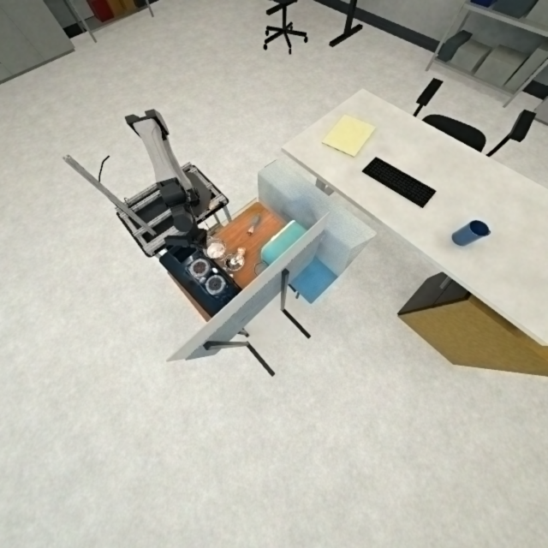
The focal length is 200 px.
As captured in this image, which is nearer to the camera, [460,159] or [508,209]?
[508,209]

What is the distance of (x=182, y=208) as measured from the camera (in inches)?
25.09

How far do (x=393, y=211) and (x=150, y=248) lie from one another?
3.907ft

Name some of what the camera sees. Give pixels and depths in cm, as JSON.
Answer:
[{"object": "mug", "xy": [470, 231], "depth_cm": 82.7}, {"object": "computer keyboard", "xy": [417, 193], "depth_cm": 99.5}]

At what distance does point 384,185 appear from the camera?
1.03m

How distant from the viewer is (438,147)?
3.638 feet

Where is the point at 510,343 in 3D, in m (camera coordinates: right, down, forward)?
(1.117, 0.329, 0.925)

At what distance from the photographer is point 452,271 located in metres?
0.87

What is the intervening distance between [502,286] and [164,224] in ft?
5.17

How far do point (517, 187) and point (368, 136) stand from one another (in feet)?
2.61

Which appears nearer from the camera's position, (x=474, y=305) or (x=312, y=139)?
(x=474, y=305)

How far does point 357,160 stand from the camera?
43.07 inches

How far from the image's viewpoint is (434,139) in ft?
3.71

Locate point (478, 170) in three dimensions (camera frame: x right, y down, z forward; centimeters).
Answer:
(109.1, -55.1, 104.7)

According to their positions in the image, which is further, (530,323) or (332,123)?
(332,123)

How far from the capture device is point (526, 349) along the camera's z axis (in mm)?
886

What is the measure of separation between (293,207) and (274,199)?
0.14m

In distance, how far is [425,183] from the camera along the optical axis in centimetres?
102.9
